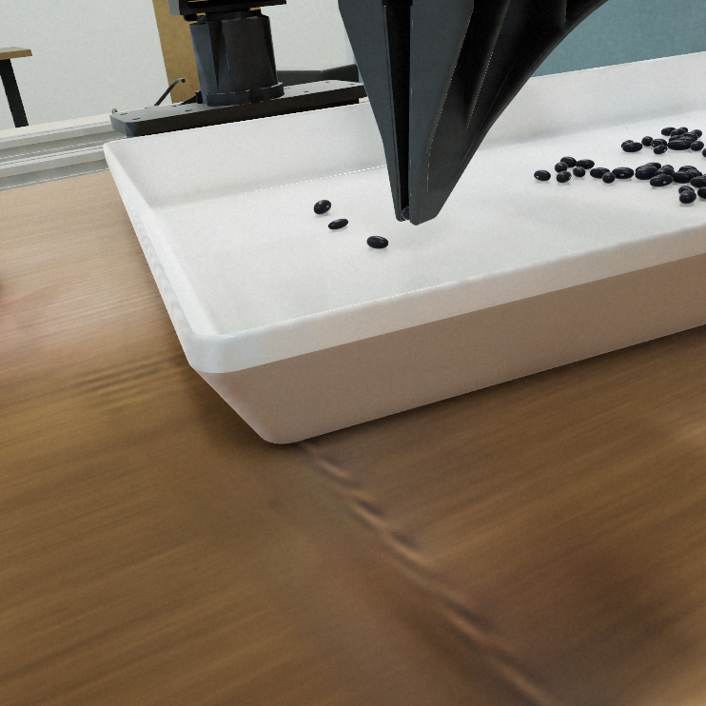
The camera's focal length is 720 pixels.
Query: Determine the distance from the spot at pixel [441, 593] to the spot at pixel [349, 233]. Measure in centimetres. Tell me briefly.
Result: 19.1 cm
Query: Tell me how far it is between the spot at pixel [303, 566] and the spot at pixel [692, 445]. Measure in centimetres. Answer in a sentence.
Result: My estimate is 8.4 cm.
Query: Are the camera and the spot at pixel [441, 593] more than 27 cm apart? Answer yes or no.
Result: no
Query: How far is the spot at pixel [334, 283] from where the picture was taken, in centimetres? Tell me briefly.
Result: Roughly 24.1 cm from the viewpoint.
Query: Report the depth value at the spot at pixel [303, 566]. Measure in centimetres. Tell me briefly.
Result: 12.7 cm from the camera.
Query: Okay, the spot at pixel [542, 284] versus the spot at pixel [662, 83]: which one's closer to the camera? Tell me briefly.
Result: Going with the spot at pixel [542, 284].
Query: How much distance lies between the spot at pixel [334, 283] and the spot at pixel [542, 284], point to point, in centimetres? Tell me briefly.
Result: Around 9.9 cm, point to point.
